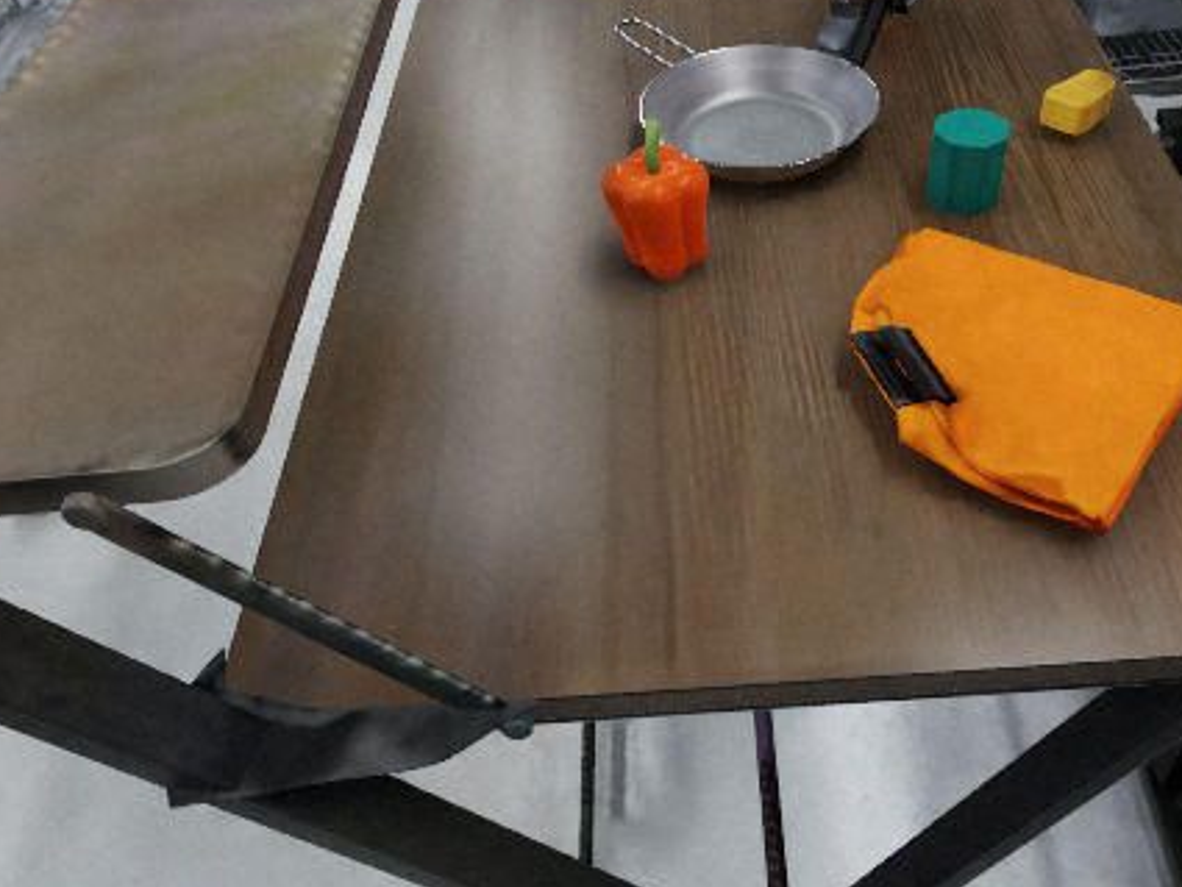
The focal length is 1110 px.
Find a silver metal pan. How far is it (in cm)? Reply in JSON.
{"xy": [802, 118], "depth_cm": 66.0}
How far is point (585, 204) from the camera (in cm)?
61.2
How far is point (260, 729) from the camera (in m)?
0.390
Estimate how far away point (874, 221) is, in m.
0.589
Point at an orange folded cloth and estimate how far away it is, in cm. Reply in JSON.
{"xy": [1091, 404], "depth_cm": 46.3}
